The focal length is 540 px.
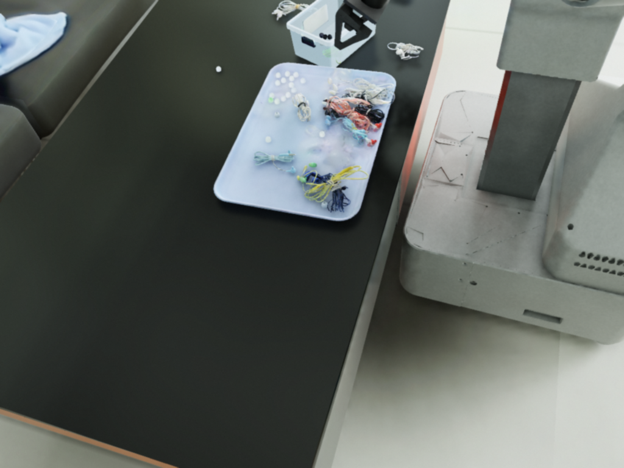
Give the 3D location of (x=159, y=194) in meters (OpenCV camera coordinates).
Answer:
(-0.273, -0.072, 0.974)

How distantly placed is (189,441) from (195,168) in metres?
0.490

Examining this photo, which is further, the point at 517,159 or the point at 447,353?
the point at 447,353

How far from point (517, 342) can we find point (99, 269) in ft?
2.932

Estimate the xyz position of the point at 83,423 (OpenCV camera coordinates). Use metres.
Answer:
(-0.314, 0.260, 0.745)

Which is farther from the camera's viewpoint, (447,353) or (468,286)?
(447,353)

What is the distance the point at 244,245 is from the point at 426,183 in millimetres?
492

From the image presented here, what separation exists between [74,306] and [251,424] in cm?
35.1

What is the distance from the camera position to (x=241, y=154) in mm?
1010

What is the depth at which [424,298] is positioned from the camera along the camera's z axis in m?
1.303

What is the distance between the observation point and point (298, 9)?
1.268 m

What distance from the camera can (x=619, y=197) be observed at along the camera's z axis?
0.936 meters

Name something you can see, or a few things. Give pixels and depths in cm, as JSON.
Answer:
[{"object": "navy earphones", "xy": [337, 191], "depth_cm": 89.7}, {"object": "black earphones", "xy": [375, 120], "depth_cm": 102.1}, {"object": "yellow earphones", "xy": [304, 180], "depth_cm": 94.2}, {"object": "sky blue earphones", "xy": [350, 122], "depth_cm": 99.9}]

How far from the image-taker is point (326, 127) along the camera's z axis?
1.032m

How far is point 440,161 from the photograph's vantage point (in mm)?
1227

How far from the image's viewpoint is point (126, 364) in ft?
2.590

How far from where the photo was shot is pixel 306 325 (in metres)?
0.801
